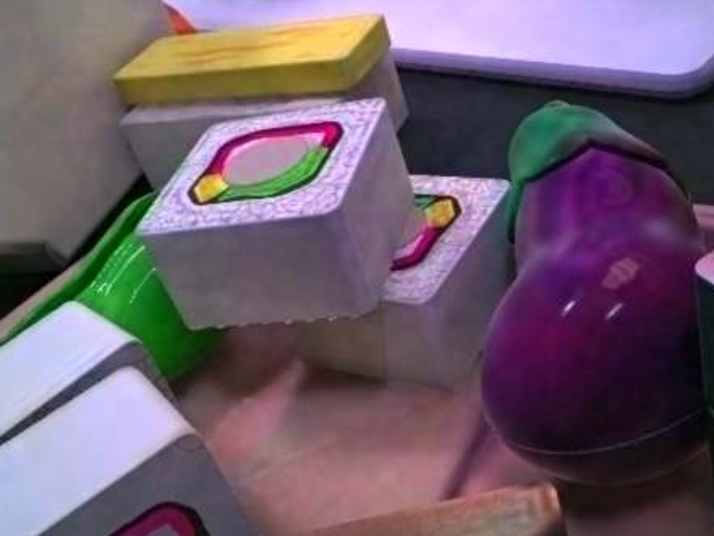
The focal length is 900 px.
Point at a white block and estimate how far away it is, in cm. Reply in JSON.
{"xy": [274, 255], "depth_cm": 14.4}
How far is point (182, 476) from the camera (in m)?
0.12
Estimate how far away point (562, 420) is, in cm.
11.6
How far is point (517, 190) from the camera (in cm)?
15.5
